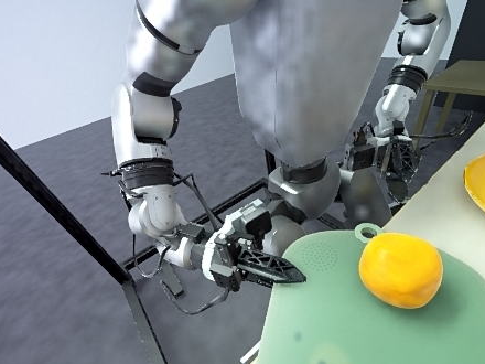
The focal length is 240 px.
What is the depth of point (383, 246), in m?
0.203
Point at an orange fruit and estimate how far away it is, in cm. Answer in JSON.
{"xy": [395, 259], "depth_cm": 19.2}
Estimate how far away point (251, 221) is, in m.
0.309
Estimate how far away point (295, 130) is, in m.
0.313
